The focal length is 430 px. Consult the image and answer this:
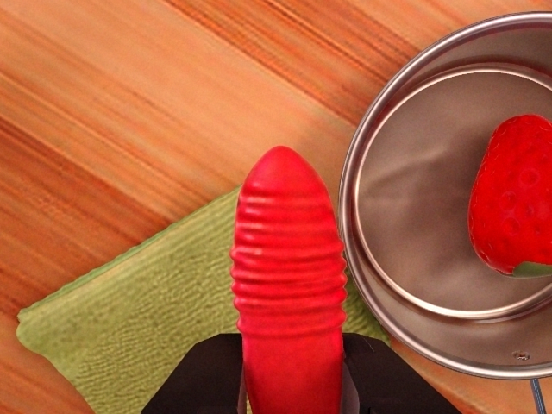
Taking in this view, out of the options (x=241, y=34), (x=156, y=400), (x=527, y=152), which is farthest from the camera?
(x=241, y=34)

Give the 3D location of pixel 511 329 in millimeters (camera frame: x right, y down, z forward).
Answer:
(76, 39, 138)

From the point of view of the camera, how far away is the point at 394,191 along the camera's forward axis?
14.0cm

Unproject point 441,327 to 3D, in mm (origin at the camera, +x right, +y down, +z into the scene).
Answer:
(53, 39, 138)

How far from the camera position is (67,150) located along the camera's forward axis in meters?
0.141

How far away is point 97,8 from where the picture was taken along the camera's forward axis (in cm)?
13.5

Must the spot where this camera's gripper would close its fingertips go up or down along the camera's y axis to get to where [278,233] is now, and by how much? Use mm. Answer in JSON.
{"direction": "up", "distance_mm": 35}

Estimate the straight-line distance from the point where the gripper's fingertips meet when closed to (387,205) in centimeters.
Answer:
6.6

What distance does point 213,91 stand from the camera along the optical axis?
5.43 inches

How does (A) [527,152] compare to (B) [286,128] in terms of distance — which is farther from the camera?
(B) [286,128]

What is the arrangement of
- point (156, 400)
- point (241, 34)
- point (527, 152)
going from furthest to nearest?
point (241, 34) → point (527, 152) → point (156, 400)

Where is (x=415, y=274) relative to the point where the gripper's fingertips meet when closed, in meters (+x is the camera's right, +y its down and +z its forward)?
(0.043, -0.018, 0.043)

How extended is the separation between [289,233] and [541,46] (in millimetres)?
94

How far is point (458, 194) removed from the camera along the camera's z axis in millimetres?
140

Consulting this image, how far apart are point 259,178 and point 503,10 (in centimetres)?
10.4

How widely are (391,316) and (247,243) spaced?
0.056 m

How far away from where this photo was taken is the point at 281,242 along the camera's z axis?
0.083m

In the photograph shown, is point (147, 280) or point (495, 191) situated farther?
point (147, 280)

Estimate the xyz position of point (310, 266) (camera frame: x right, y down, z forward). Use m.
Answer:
(0.007, 0.012, 0.084)

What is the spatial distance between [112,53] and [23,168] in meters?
0.048

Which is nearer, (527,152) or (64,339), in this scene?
(527,152)

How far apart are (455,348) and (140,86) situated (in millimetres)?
126

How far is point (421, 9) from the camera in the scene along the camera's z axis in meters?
0.134

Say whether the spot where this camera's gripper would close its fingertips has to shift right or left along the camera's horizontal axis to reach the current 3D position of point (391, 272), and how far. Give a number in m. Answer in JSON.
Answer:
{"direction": "right", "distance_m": 0.035}

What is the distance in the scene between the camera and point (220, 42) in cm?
13.6

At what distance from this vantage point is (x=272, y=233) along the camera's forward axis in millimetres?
84
